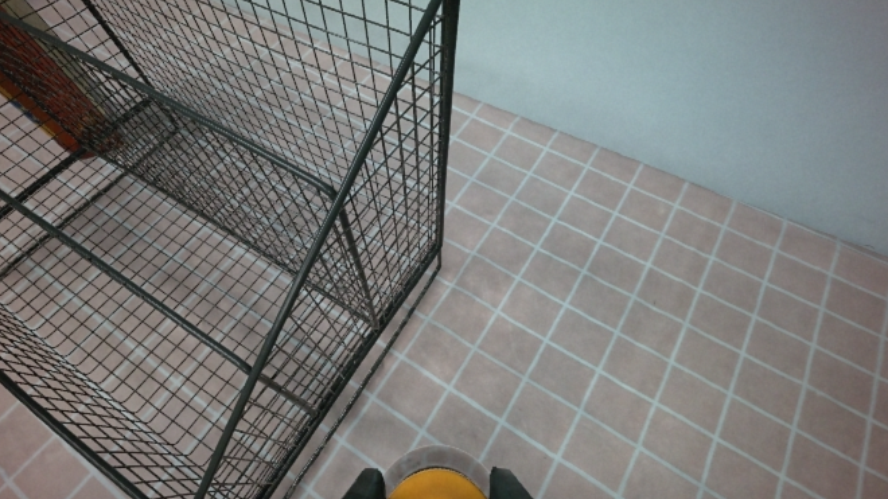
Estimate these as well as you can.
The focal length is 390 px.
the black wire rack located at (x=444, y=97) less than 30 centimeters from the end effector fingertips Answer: yep
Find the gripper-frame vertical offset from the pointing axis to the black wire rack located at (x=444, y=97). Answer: up 14.4 centimeters
